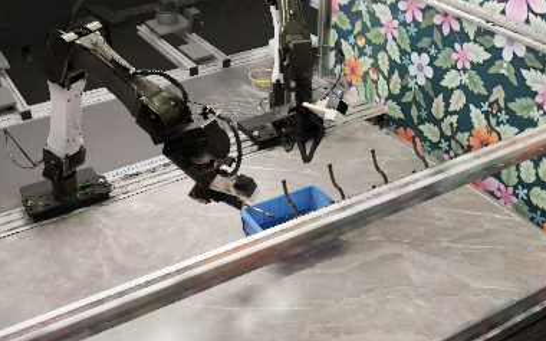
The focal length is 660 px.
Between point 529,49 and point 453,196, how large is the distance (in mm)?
367

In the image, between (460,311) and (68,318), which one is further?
(460,311)

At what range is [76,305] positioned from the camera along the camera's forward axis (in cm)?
70.7

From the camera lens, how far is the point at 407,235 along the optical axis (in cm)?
145.8

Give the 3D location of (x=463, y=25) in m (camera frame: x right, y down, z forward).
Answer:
(0.450, -0.345, 1.599)

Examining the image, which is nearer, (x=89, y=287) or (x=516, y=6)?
(x=89, y=287)

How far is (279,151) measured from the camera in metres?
1.746

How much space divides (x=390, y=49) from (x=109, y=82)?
911mm

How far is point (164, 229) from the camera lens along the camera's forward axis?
1465 mm

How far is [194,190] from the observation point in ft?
4.179

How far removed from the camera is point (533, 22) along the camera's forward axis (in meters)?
1.430

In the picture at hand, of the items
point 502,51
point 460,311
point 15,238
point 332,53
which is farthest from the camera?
point 332,53

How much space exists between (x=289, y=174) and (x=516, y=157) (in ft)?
2.370

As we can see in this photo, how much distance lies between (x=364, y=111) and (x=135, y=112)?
905 millimetres

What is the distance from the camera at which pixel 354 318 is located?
1.248 metres

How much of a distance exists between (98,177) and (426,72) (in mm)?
886

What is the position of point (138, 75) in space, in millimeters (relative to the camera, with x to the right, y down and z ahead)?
(-249, -176, 1207)

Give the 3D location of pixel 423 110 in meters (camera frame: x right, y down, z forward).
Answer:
(0.402, -0.162, 1.802)

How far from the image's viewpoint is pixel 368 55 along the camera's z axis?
1926mm

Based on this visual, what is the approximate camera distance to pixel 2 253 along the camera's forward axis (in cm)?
138.7

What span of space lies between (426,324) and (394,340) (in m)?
0.075

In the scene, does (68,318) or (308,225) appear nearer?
(68,318)

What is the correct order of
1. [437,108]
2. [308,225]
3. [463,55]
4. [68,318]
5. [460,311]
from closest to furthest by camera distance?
[68,318] → [308,225] → [460,311] → [463,55] → [437,108]
